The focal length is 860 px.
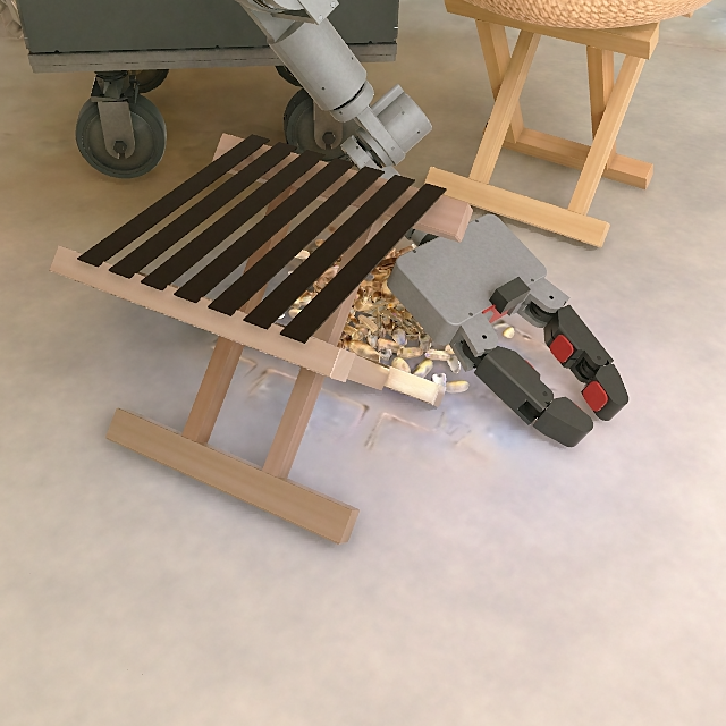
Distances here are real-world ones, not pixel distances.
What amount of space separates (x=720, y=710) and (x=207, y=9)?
1.036 m

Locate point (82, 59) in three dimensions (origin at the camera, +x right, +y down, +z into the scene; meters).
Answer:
(-0.390, -0.422, 1.199)

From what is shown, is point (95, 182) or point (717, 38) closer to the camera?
point (95, 182)

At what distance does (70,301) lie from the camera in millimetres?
1186

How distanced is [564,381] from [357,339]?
0.888 feet

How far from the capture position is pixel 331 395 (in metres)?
1.058

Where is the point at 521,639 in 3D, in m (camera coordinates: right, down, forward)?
(0.149, 0.260, 0.813)

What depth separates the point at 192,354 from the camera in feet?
3.638

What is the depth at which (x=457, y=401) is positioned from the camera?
3.465 feet

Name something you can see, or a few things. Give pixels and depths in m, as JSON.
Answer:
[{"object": "wooden stool", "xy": [234, 329], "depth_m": 0.731}]

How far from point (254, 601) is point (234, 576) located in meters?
0.036

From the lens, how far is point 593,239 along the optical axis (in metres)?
1.293

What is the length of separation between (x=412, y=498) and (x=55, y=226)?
0.746 meters

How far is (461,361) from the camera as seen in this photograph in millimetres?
1016

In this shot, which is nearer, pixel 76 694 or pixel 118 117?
pixel 76 694

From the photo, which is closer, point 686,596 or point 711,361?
point 686,596

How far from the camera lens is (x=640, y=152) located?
61.37 inches

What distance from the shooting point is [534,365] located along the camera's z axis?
1109mm
